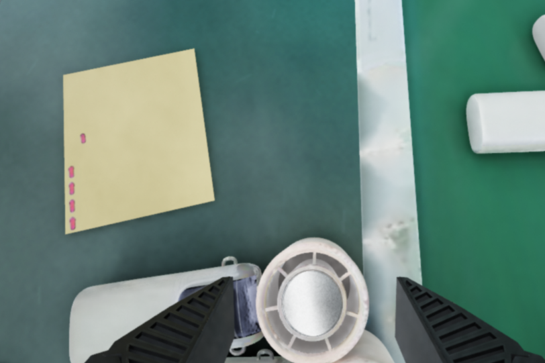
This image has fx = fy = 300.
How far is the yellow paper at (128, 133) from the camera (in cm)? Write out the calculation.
Actual span ≈ 12.1 cm
Edges: (119, 63), (140, 217)
Apparent span = √((140 - 119)² + (217 - 63)²) = 155 px
Depth = focal length · actual span / apparent span = 300 · 12.1 / 155 = 23.4 cm
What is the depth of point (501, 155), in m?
0.230
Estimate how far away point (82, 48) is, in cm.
24.0
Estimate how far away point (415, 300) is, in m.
0.110
